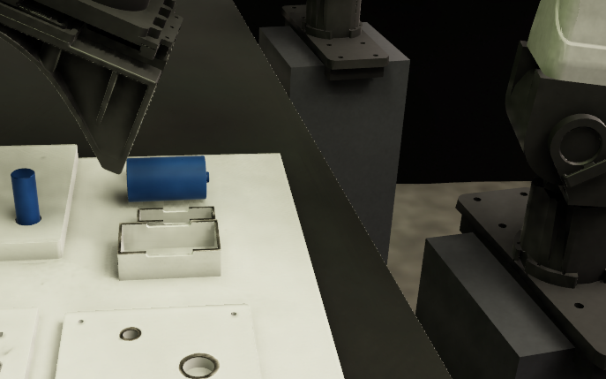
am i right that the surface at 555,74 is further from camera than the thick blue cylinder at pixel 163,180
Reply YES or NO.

NO

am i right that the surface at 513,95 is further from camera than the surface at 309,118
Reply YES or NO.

NO

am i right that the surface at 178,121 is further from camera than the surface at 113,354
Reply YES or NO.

YES

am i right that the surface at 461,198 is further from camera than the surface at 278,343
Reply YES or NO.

YES

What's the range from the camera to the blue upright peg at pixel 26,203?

0.580 metres

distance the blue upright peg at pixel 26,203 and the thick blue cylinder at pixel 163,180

0.100 metres

